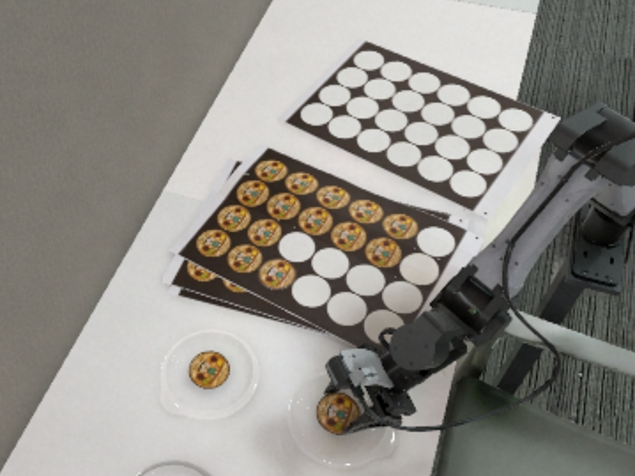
(1) I'd like to know the width of the clear lid @ (177, 363). Answer in a sentence.
Solution: The true width of the clear lid @ (177, 363) is 15.2cm.
(2) Distance from the used sticker sheet @ (444, 158) to the clear plastic container lid @ (345, 448)? Answer in a sentence.
Solution: The distance of the clear plastic container lid @ (345, 448) from the used sticker sheet @ (444, 158) is about 61.0cm.
(3) Find the distance between the sticker sheet @ (368, 238) and the clear lid @ (177, 363). Answer in a sentence.
Solution: The 3D distance between the sticker sheet @ (368, 238) and the clear lid @ (177, 363) comes to 39.8cm.
